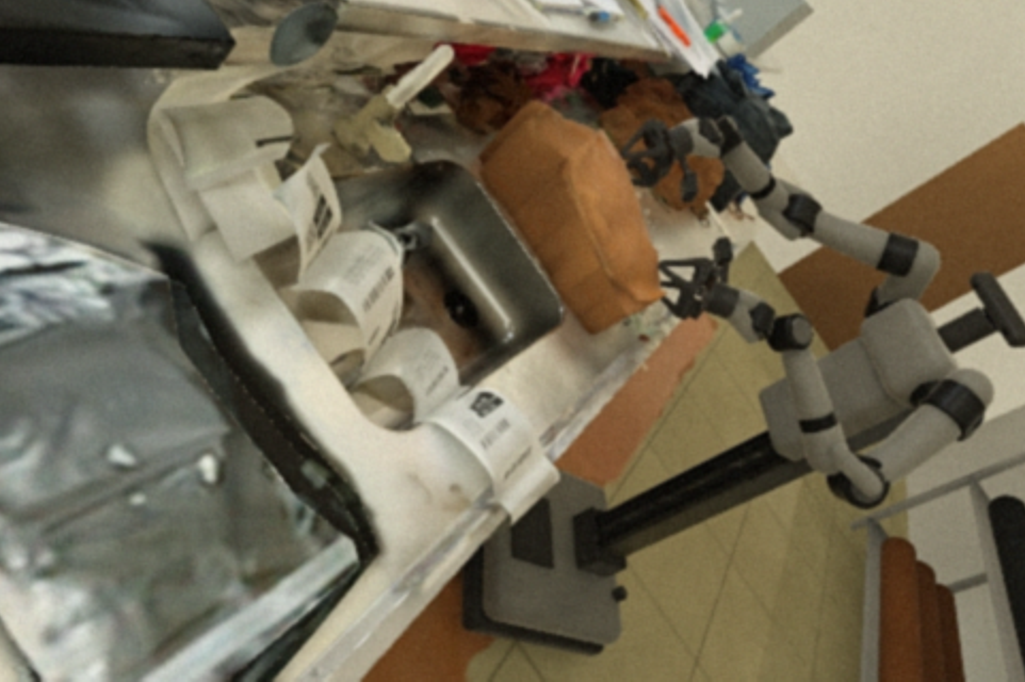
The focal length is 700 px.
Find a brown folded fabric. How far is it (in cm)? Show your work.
Location: (631, 239)
Edge pixels: (585, 140), (651, 300)
Span in pixels = sqrt((651 - 585)^2 + (300 - 140)^2) = 173 px
Physical span: about 27.3 cm
Distance = focal length * physical span / span in pixels = 700 * 27.3 / 173 = 110.5 cm
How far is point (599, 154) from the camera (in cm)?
116.7
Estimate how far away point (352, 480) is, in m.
0.635
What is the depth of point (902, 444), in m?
1.221
